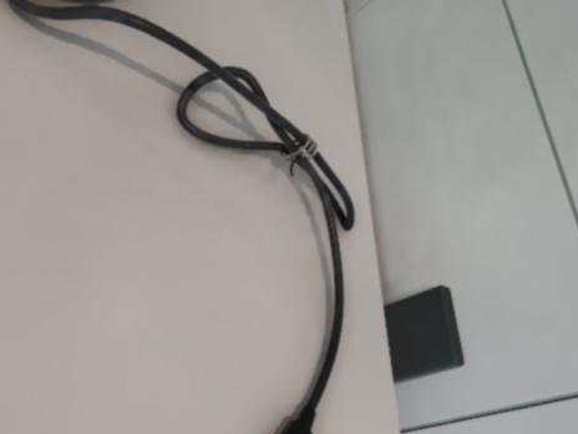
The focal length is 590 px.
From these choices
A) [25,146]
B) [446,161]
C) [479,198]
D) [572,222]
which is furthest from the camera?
[446,161]

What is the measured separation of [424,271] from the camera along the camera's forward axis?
1.367 ft

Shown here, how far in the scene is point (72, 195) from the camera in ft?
0.94

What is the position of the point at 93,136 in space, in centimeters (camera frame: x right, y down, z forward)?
(-9.9, -4.2, 30.6)

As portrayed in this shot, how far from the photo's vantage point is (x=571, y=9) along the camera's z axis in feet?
1.25

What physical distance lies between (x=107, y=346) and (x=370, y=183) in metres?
0.27

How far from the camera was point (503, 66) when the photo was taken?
412mm

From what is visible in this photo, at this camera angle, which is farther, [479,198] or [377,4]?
[377,4]

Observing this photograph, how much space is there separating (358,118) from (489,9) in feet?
0.47

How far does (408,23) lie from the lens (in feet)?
1.64

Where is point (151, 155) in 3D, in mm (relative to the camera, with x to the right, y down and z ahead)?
(-75, -34, 328)

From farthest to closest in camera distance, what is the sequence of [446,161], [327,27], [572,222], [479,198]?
[327,27] → [446,161] → [479,198] → [572,222]

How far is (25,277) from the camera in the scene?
25.8cm

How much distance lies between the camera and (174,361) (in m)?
0.29

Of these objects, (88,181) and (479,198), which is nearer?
(88,181)

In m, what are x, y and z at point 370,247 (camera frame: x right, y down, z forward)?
(0.061, 0.022, 0.440)

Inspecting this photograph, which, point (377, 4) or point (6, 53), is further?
point (377, 4)

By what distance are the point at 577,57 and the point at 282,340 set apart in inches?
10.31

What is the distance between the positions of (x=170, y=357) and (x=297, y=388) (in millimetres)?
83

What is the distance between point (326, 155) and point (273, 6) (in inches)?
5.28

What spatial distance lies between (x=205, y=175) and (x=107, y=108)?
6.6cm

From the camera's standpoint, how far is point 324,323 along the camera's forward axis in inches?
14.75

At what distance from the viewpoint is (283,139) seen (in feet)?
1.19
